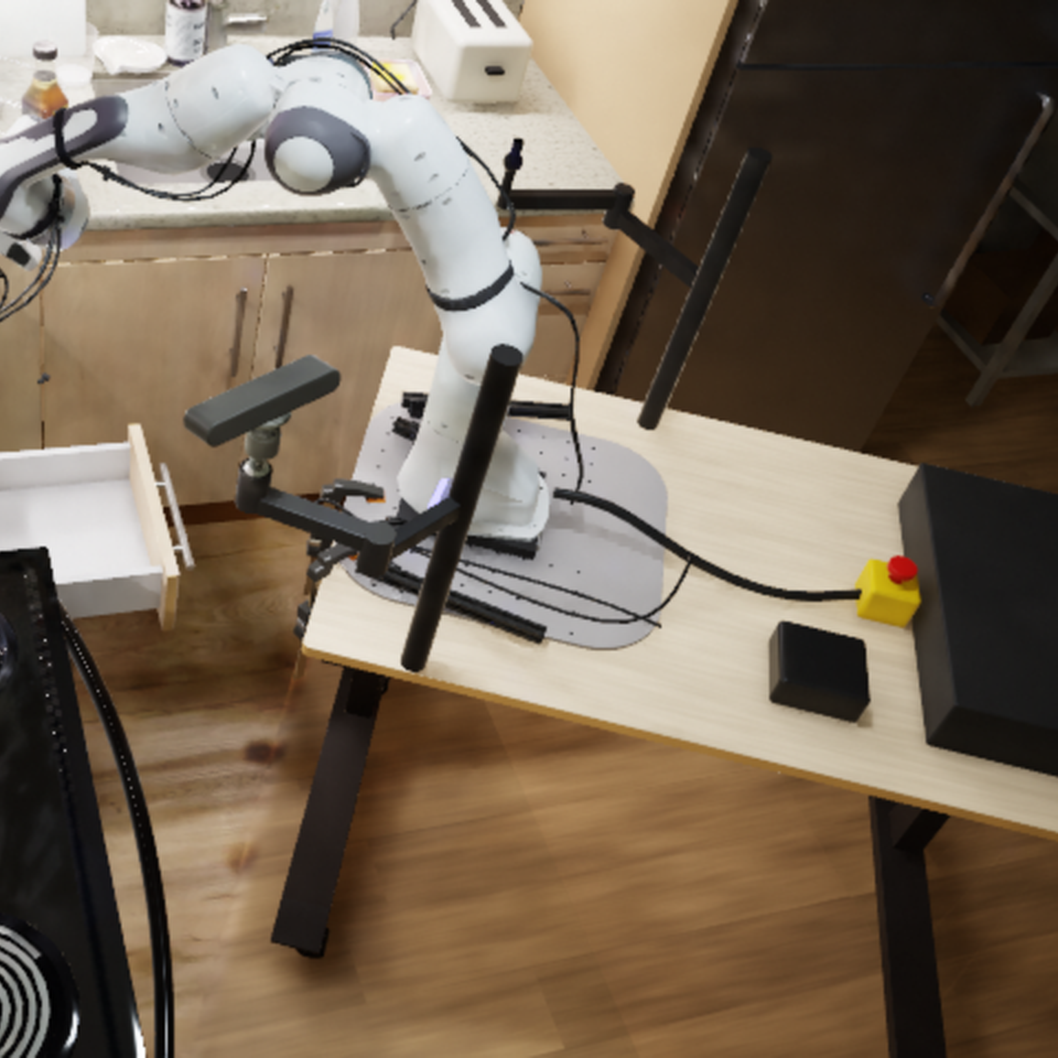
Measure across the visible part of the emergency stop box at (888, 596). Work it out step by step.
Physical size ≈ 9.8 cm
Opposite edges: (888, 559), (888, 625)
Size in pixels = 625 - 559 = 66 px
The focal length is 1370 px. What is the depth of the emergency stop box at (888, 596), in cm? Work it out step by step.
Depth = focal length · physical size / size in pixels = 1370 · 9.8 / 66 = 203.4 cm
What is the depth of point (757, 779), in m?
2.790
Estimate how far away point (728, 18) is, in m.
2.309
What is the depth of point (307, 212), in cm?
243.8
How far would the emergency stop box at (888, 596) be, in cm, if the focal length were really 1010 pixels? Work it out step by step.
Depth = focal length · physical size / size in pixels = 1010 · 9.8 / 66 = 150.0 cm
